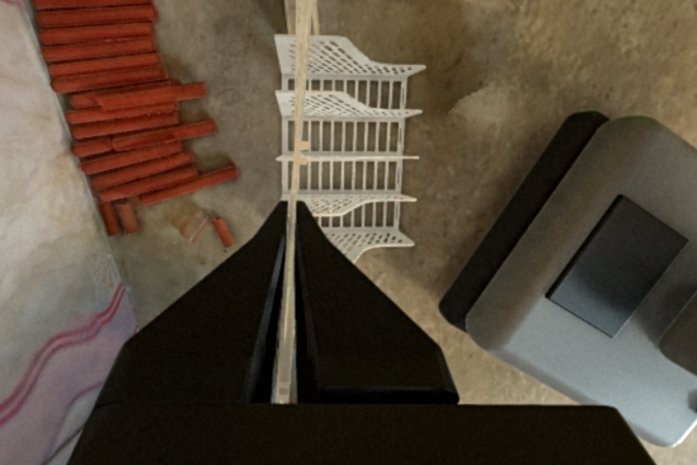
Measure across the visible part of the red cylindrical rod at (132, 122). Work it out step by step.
Physical size ≈ 21.0 cm
Opposite edges: (71, 132), (178, 116)
Size in pixels = √((178 - 71)² + (132 - 116)²) = 108 px
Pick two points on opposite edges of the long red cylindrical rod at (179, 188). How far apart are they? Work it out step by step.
Physical size ≈ 20.4 cm
Opposite edges: (142, 200), (237, 170)
Size in pixels = √((237 - 142)² + (200 - 170)²) = 100 px
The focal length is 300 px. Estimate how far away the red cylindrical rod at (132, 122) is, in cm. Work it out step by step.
Distance = focal length × physical size / size in pixels = 300 × 21.0 / 108 = 58.3 cm
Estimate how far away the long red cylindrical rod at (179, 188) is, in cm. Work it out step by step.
Distance = focal length × physical size / size in pixels = 300 × 20.4 / 100 = 61.2 cm
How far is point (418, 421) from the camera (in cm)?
3.8
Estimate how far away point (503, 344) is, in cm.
50.9
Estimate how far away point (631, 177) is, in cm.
47.4
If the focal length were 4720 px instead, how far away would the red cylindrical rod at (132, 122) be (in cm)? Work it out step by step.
Distance = focal length × physical size / size in pixels = 4720 × 21.0 / 108 = 917.8 cm
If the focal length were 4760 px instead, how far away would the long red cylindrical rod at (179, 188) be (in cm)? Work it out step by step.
Distance = focal length × physical size / size in pixels = 4760 × 20.4 / 100 = 971.0 cm
